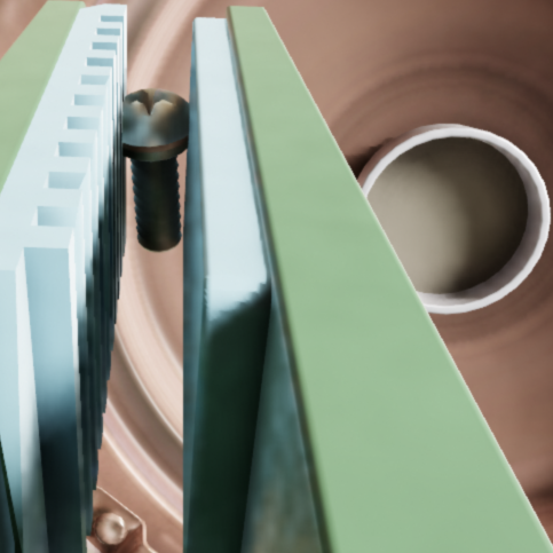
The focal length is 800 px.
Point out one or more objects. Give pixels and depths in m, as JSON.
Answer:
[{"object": "screw", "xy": [158, 199], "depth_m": 0.076}]

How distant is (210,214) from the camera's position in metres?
0.040

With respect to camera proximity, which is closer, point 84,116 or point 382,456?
point 382,456

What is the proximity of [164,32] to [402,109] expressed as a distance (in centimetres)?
5.3

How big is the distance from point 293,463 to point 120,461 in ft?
0.451

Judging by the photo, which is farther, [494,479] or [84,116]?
[84,116]

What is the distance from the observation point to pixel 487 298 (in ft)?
0.547

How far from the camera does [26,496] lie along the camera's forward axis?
3.7cm

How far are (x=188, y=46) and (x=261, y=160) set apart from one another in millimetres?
128

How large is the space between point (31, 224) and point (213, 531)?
19mm

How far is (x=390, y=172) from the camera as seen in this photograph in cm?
17.2

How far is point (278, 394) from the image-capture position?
32 millimetres

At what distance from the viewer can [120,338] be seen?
0.527ft

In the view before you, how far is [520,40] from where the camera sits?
167 millimetres

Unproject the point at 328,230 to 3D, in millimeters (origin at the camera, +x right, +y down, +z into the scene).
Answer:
(2, -2, 38)

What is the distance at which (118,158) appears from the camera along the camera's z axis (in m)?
0.067

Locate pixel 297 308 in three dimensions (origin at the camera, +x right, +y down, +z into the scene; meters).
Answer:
(0.001, 0.001, 0.032)
